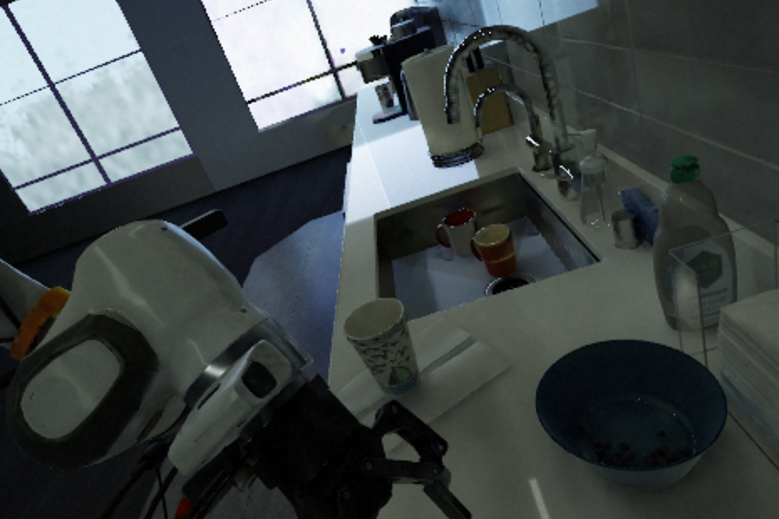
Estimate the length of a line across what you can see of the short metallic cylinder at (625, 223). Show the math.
Real span ≈ 6.7 cm
Edges: (623, 209), (629, 249)
Span in pixels = √((629 − 623)² + (249 − 209)²) = 40 px
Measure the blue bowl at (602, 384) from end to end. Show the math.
Real span ≈ 17.5 cm
Edges: (568, 353), (698, 460)
Span in pixels = √((698 − 568)² + (460 − 353)²) = 168 px
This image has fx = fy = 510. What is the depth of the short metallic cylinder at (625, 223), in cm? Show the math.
Depth = focal length × real span / span in pixels = 510 × 6.7 / 40 = 85.4 cm
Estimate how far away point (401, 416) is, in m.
0.406
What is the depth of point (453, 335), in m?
0.809
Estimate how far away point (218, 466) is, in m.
0.406
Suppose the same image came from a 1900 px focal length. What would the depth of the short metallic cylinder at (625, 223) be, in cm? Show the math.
Depth = focal length × real span / span in pixels = 1900 × 6.7 / 40 = 318.2 cm
